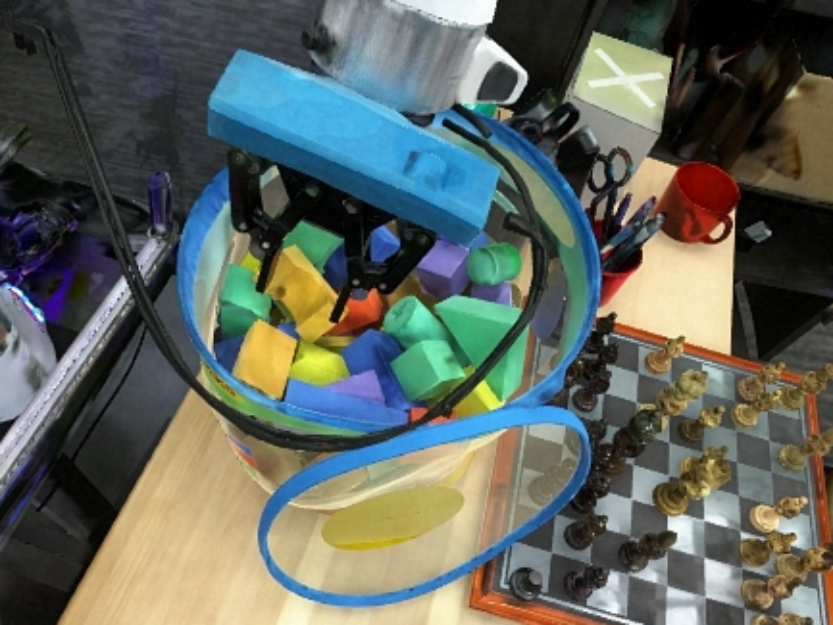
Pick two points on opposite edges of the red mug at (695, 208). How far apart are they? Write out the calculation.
Actual size ≈ 11.1 cm
Edges: (685, 242), (710, 165)
Apparent size = √((710 − 685)² + (242 − 165)²) = 81 px
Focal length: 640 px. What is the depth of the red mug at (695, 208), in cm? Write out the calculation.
Depth = focal length × actual size / apparent size = 640 × 11.1 / 81 = 87.7 cm
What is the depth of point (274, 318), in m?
0.638
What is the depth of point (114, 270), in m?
0.883
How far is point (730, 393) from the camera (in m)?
0.761
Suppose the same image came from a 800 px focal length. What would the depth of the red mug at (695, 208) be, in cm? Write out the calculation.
Depth = focal length × actual size / apparent size = 800 × 11.1 / 81 = 109.6 cm
